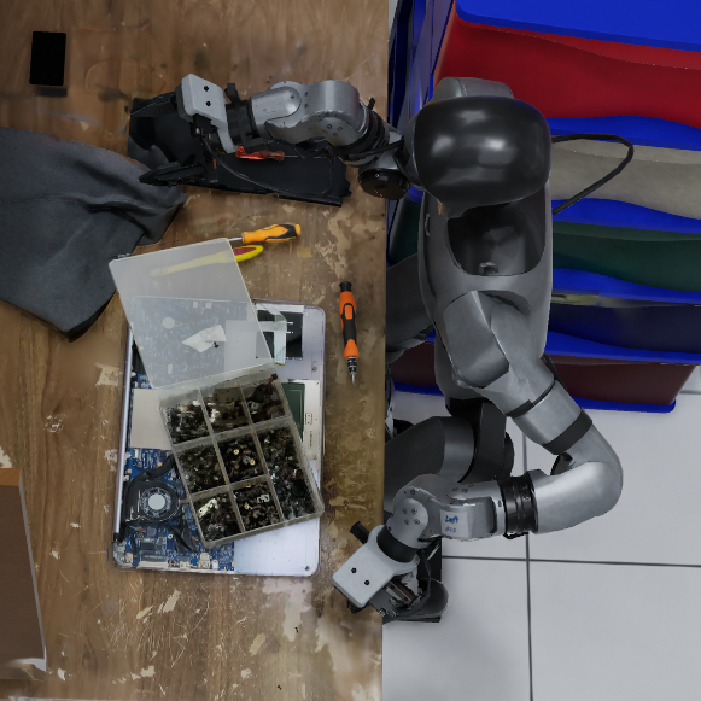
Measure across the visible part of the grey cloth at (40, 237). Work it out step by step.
Physical span: about 21.7 cm
Edge pixels: (4, 301), (93, 146)
Span in the image = sqrt((93 - 4)^2 + (301 - 146)^2) = 179 px
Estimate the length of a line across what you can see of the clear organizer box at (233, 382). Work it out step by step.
Physical span: about 14.3 cm
Edge pixels: (159, 407), (274, 369)
Span in the image = sqrt((274 - 159)^2 + (407 - 369)^2) = 121 px
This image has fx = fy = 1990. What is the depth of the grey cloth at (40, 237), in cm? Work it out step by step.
Depth = focal length * physical span / span in the image = 1990 * 21.7 / 179 = 241.2 cm
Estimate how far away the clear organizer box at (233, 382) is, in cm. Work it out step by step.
Depth = focal length * physical span / span in the image = 1990 * 14.3 / 121 = 235.2 cm
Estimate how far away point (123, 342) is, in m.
2.38
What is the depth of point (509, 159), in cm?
195.9
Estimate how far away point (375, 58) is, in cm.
257.5
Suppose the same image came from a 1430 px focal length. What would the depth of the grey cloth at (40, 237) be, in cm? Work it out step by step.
Depth = focal length * physical span / span in the image = 1430 * 21.7 / 179 = 173.4 cm
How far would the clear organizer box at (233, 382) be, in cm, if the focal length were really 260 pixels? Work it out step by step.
Depth = focal length * physical span / span in the image = 260 * 14.3 / 121 = 30.7 cm
